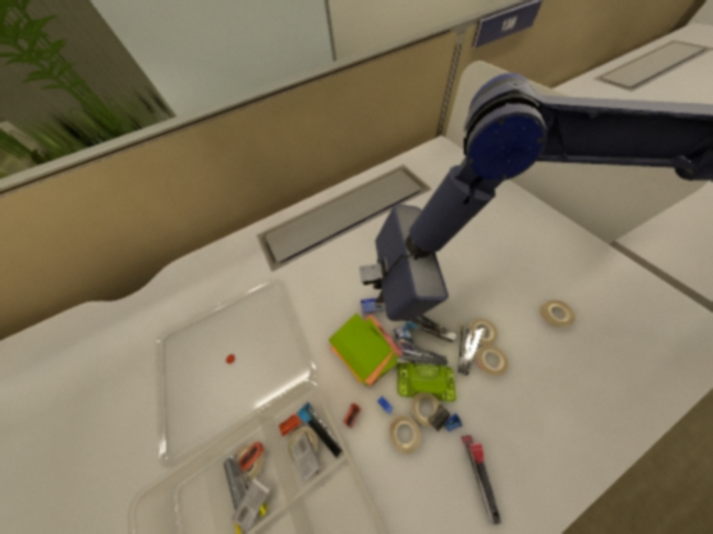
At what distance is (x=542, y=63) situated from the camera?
76.8cm

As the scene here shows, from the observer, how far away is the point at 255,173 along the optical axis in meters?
0.56

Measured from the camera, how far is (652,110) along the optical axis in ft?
0.48

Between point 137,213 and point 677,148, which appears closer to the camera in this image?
point 677,148

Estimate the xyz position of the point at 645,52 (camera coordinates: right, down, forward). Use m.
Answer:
(1.187, -0.883, 0.881)

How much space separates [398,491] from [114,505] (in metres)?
0.46

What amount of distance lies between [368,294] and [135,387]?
0.51 meters

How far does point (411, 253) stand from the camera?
27.0 centimetres

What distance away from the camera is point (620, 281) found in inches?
17.39

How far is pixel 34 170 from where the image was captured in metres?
0.38

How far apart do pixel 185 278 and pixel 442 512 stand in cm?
69.6

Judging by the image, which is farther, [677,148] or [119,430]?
[119,430]

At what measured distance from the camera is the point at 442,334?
1.351ft

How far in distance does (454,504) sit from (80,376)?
75.7cm

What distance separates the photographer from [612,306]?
420mm

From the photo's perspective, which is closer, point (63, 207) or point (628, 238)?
point (63, 207)

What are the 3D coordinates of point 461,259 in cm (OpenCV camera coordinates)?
(24.7, -1.8, 50.3)
